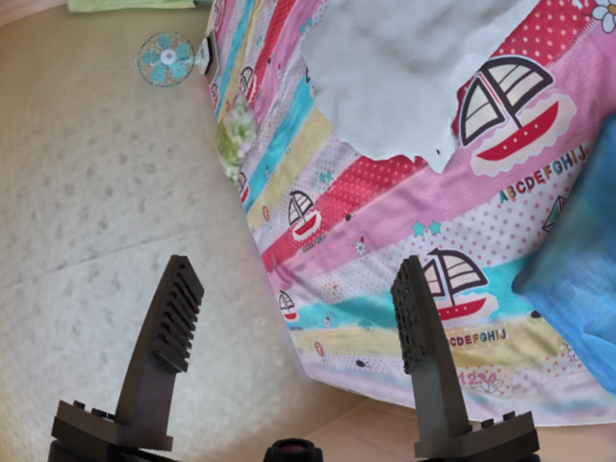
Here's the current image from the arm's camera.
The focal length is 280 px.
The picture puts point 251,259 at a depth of 1.34 m.
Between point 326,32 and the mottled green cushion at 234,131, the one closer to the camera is point 326,32.
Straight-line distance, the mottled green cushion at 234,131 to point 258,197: 0.31 m.
